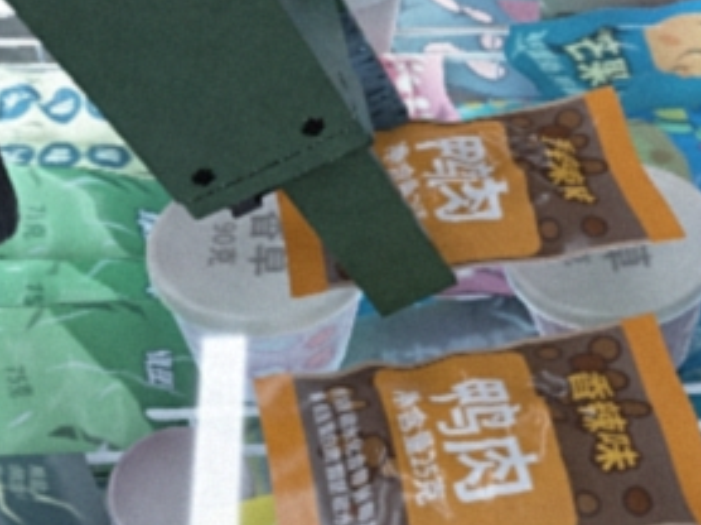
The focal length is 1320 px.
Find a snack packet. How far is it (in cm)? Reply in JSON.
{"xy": [545, 430], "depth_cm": 34.3}
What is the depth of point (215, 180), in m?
0.278
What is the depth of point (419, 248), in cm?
35.9
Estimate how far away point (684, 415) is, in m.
0.357
